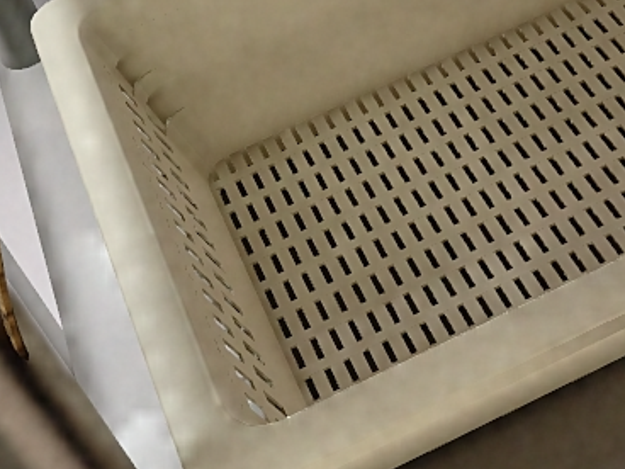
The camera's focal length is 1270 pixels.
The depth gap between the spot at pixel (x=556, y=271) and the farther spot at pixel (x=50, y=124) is 16.4 cm.
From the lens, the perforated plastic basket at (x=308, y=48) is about 74.0 cm away.
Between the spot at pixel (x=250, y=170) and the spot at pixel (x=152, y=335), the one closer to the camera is the spot at pixel (x=152, y=335).
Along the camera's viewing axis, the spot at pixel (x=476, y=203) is 69.5 cm out.
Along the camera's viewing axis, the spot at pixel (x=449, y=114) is 75.7 cm out.
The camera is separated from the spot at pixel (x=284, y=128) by 76.3 cm.
